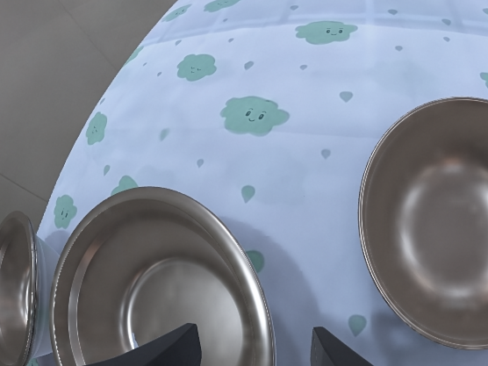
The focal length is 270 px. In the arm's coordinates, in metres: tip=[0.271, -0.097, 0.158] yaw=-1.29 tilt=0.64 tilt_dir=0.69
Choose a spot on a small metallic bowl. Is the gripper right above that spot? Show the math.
Small metallic bowl: pixel (484, 182)
Spot straight below the gripper: (308, 318)
Gap right in the image ≈ 0.126 m
Gap up in the image ≈ 0.070 m
Image right, in the arm's axes = (cos(yaw), sin(yaw)) = (cos(-1.29), sin(-1.29)) = (0.277, -0.961)
Image up, in the arm's axes = (-sin(yaw), cos(yaw)) = (0.961, 0.277)
Move = gap right * image right + gap up * image up = 0.126 * (0.277, -0.961) + 0.070 * (0.961, 0.277) = (0.102, -0.102) m
New position = tip + move = (0.271, -0.097) + (0.102, -0.102) = (0.373, -0.199) m
Length of the move = sqrt(0.102^2 + (-0.102)^2) = 0.144 m
Lined up (within 0.02 m)? 0.144 >= 0.02, so no
